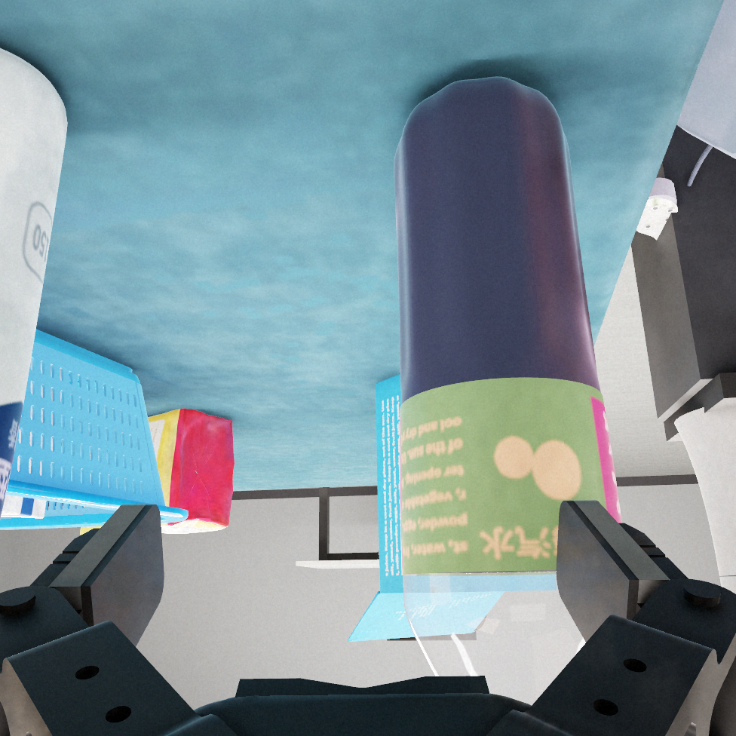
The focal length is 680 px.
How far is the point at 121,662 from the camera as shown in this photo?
7.7 cm

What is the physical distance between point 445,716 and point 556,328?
0.13m

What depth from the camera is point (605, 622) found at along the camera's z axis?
8.5 cm

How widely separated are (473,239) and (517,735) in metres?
0.15

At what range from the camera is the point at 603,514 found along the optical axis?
133 millimetres

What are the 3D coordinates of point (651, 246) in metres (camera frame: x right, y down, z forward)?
(0.285, -0.123, 0.679)

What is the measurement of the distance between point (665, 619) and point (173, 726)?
2.63 inches

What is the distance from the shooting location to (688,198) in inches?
24.10

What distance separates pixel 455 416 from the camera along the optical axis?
0.18 m

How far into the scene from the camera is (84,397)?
0.44m

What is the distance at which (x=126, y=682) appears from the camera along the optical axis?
74 mm

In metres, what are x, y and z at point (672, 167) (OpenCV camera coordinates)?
(0.282, -0.186, 0.624)

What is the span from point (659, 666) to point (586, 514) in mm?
58

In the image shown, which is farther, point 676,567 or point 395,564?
point 395,564

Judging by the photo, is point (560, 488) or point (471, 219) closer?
point (560, 488)

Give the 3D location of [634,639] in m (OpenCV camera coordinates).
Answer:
(0.032, 0.033, 0.082)

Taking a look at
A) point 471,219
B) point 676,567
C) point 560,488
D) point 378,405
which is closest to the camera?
point 676,567

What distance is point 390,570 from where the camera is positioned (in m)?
0.49

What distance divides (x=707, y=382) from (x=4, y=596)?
1.911 ft

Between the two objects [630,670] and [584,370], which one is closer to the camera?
[630,670]

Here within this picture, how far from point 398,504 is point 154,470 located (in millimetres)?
178

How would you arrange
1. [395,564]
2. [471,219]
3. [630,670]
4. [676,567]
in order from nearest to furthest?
[630,670] < [676,567] < [471,219] < [395,564]

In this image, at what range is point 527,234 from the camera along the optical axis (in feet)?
0.64
